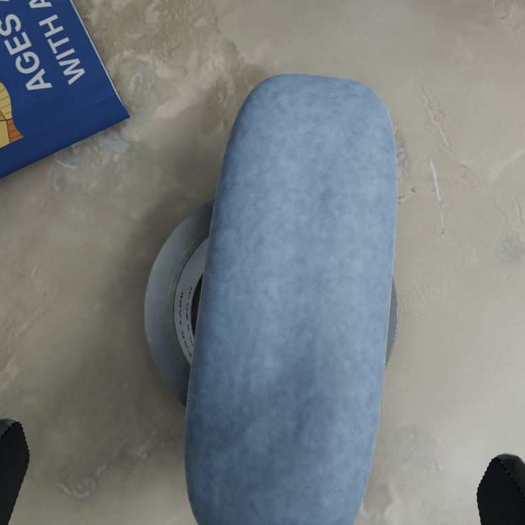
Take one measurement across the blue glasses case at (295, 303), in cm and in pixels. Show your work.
Actual size ≈ 6.2 cm
Endpoints: (200, 294), (389, 313)
Size in the image = √((389 − 200)² + (313 − 294)²) = 190 px
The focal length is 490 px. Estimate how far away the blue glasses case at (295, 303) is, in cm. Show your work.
Distance from the camera = focal length × actual size ÷ size in the image = 490 × 6.2 ÷ 190 = 16.0 cm
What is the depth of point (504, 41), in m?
0.256
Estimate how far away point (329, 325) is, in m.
0.151
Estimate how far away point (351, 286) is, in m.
0.154
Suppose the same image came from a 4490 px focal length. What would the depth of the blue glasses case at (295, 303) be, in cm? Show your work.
Distance from the camera = focal length × actual size ÷ size in the image = 4490 × 6.2 ÷ 190 = 146.5 cm
